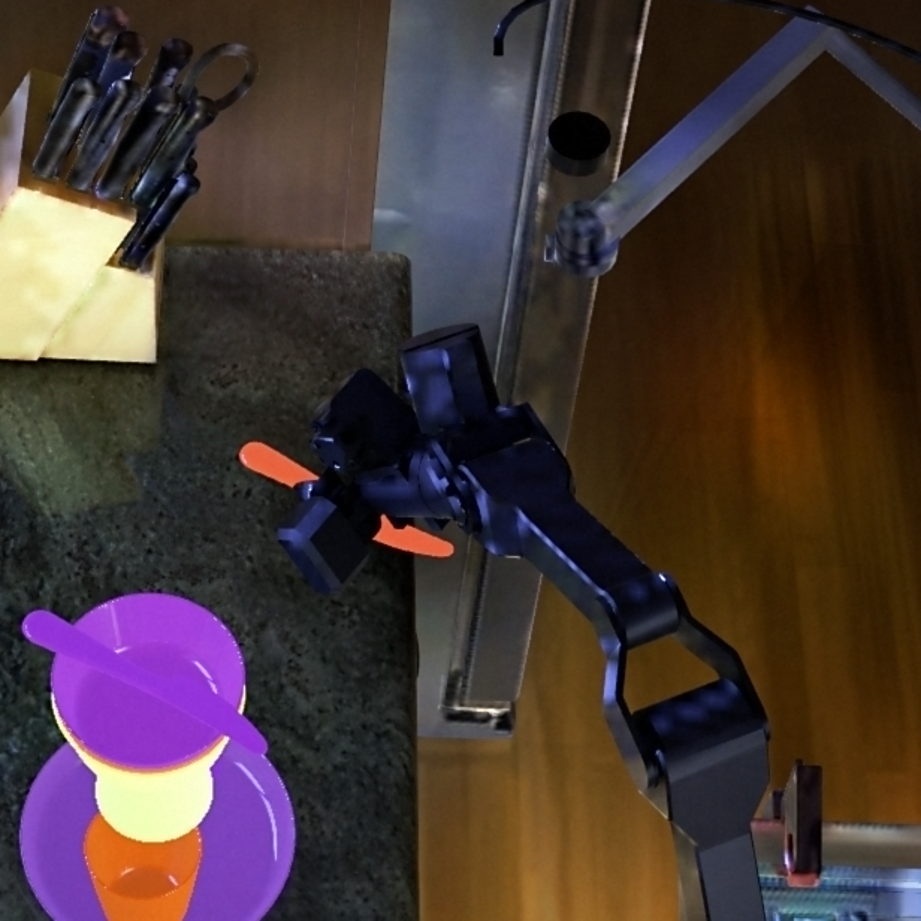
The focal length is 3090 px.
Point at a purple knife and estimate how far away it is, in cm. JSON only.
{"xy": [222, 716], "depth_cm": 188.8}
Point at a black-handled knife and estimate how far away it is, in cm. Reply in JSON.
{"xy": [118, 174], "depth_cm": 214.6}
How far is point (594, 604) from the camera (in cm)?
188.0
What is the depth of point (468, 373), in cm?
206.1
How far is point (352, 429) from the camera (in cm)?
212.8
